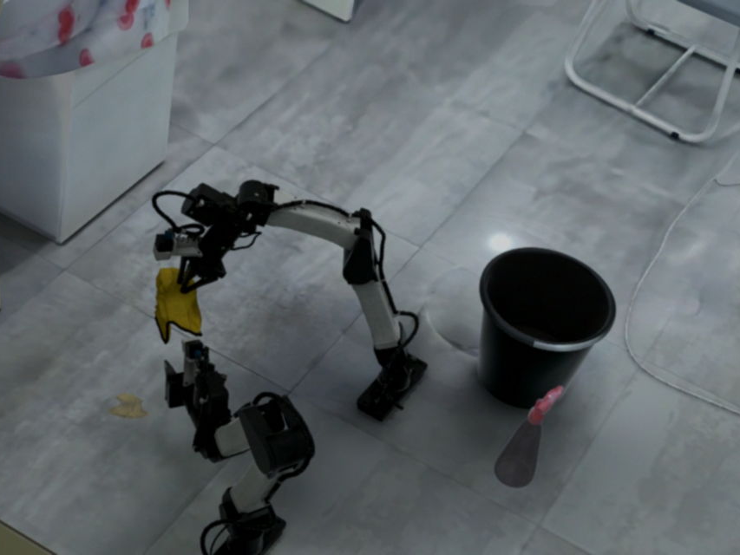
Judging from the image, how far is pixel (239, 441) from pixel (262, 504) in feet? Return JSON.
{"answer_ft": 0.5}
Give the 3D distance separating the pale yellow spill at (128, 406) and pixel (363, 253). Give it in feet. Return JSON.
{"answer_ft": 2.0}
How far off is the yellow cloth at (168, 294) from the black bucket at (535, 319) in feet? Return JSON.
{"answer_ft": 2.9}
How far would I have to move to get from pixel (327, 235) to the spray bottle at (523, 457) in a straight line in feet? Return JSON.
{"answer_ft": 2.0}
Camera-to-pale yellow spill at (128, 406) range in feet? Return JSON.
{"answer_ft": 10.2}
Estimate the camera's range to the spray bottle at (523, 457). Give it in feet. Return JSON.
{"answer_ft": 10.1}
